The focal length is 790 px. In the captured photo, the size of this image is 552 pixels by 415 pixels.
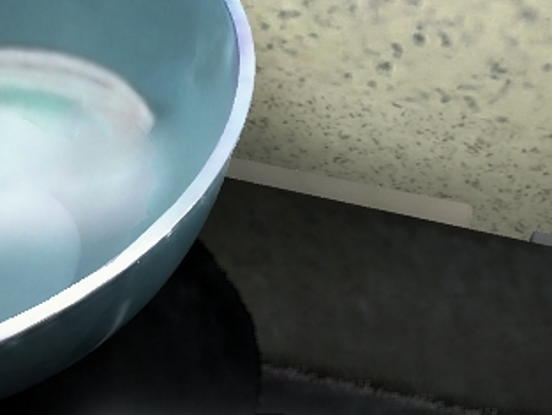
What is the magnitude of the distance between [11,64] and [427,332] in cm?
27.3

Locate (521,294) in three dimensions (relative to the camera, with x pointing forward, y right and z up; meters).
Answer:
(0.400, 0.125, -0.044)

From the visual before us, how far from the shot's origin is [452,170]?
48.7 centimetres

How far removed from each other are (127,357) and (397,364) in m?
0.129

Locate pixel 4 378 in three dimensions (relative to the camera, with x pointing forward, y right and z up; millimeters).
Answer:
(261, -90, -57)

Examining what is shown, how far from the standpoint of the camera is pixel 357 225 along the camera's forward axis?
1.410 ft

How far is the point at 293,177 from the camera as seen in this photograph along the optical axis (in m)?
0.484

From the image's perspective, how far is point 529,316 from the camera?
39.1 cm

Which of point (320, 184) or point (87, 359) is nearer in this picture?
point (87, 359)

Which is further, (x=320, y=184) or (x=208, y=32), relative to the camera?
(x=320, y=184)

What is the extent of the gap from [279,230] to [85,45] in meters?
0.148

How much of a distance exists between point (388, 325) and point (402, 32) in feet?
0.508

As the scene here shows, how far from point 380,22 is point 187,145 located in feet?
0.404

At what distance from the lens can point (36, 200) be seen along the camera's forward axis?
17.26 inches

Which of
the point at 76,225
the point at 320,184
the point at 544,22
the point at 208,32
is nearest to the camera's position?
the point at 208,32

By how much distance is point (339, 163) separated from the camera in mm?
508

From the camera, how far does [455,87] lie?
44.0 centimetres

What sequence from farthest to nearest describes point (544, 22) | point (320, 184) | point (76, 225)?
point (320, 184) → point (76, 225) → point (544, 22)

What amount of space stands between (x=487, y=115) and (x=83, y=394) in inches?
10.42

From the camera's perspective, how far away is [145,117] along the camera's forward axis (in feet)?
1.382

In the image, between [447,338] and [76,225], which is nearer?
[447,338]

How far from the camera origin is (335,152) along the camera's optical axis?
19.74 inches

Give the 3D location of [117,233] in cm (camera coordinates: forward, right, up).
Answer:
(40.8, -8.2, -1.4)
